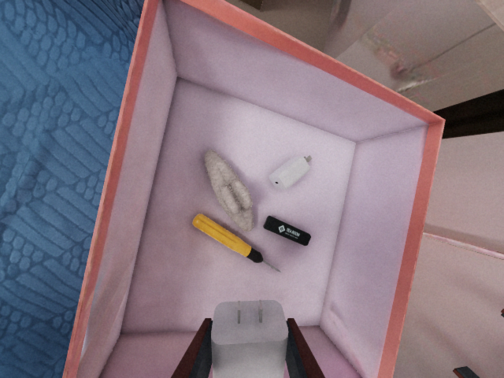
The separation between the fingertips and the yellow handled screwdriver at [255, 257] measures one hundred twenty-nine millimetres.
In the wrist camera image, pointing straight at the black rectangular bar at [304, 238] requires the gripper to move up.
In the gripper's frame, the small white charger at [286, 171] sits relative to its pointing line, up or down, at one hundred thirty-four millimetres up.
Moving straight along its axis, the tool tip reaches the level of the black rectangular bar after one hundred fifty-two millimetres.
For the fingers to line up with the small white charger at [286, 171], the hand should shift forty-six millimetres right.
